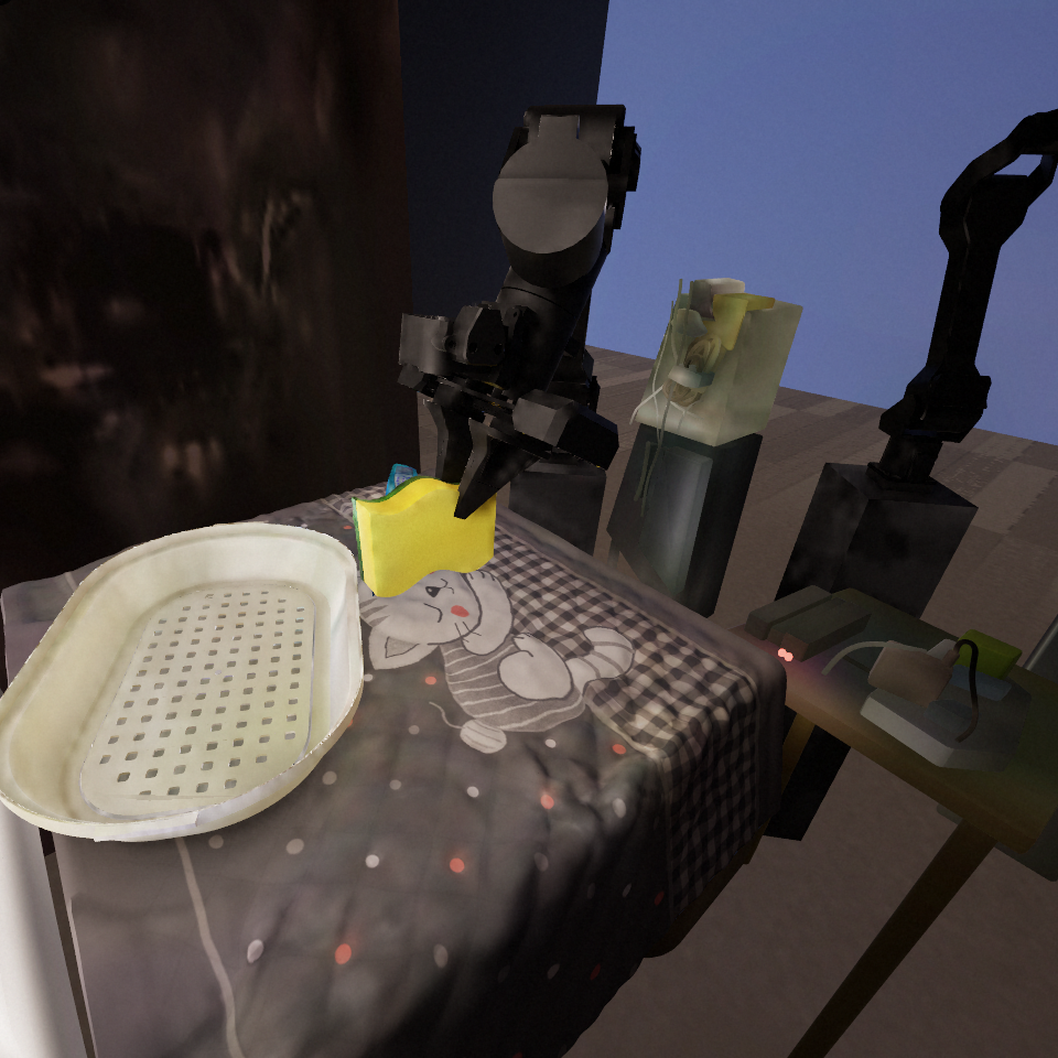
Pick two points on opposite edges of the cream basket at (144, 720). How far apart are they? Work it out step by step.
Real span ~ 22.3 cm
Edges: (2, 695), (363, 669)
Span in the image = sqrt((363 - 2)**2 + (695 - 669)**2) = 362 px
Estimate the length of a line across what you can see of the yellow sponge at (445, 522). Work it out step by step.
Real span ~ 10.6 cm
Edges: (358, 551), (495, 507)
Span in the image = sqrt((495 - 358)**2 + (551 - 507)**2) = 144 px
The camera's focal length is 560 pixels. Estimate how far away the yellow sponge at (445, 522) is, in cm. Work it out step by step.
Distance = focal length * real span / span in the image = 560 * 10.6 / 144 = 41.2 cm
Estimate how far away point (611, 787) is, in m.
0.359
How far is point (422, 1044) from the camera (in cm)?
26.5
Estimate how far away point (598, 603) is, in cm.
53.4
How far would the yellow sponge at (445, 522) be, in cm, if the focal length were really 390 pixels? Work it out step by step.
Distance = focal length * real span / span in the image = 390 * 10.6 / 144 = 28.7 cm
